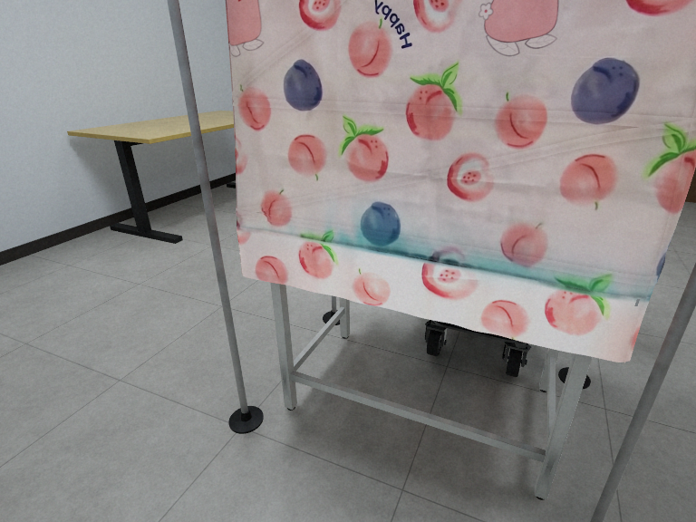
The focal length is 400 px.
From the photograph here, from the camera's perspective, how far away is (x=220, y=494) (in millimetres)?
1225

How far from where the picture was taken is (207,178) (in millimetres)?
1082

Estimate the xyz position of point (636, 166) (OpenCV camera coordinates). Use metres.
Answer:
(0.528, -0.173, 0.706)

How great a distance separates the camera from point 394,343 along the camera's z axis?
6.066 ft

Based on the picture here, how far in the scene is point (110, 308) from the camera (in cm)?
217.0

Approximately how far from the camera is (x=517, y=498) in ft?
3.837

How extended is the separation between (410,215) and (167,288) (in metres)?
1.851

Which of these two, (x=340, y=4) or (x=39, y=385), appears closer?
(x=340, y=4)

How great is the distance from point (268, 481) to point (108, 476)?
501 millimetres

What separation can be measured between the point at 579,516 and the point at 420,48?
4.280 feet

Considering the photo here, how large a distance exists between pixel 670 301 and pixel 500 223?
1.933 metres

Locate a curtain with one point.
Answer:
[392,190]

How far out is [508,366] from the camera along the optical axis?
155.5 cm

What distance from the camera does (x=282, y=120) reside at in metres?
0.982

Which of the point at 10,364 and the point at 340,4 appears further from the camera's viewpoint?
the point at 10,364

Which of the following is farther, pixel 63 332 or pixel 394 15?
pixel 63 332

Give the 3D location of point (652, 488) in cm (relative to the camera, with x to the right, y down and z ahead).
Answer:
(93.0, 69.4, 118.0)

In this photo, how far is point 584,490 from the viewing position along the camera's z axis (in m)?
1.182
